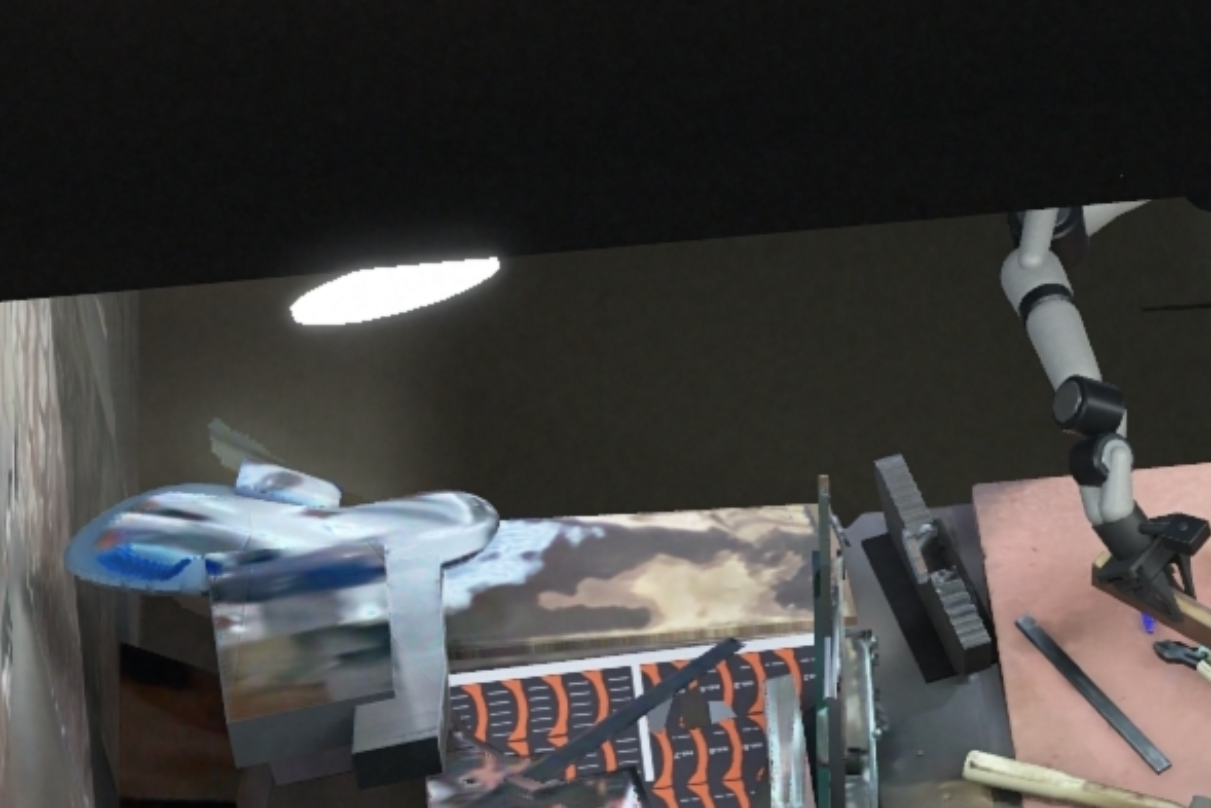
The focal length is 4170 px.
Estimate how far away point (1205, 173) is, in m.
2.851
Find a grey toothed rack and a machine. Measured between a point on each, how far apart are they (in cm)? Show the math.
Grey toothed rack: at (918, 558), depth ≈ 476.6 cm
Machine: at (297, 628), depth ≈ 473.4 cm
Difference in the image plane ≈ 71.0 cm
Depth difference = 476.6 − 473.4 = 3.2 cm
Total distance = √(difference in the image plane² + depth difference²) = √(71.0² + 3.2²) = 71.1 cm
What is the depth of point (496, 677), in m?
4.783
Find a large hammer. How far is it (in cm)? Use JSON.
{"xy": [1024, 776], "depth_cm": 460.7}
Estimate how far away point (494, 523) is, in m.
4.849
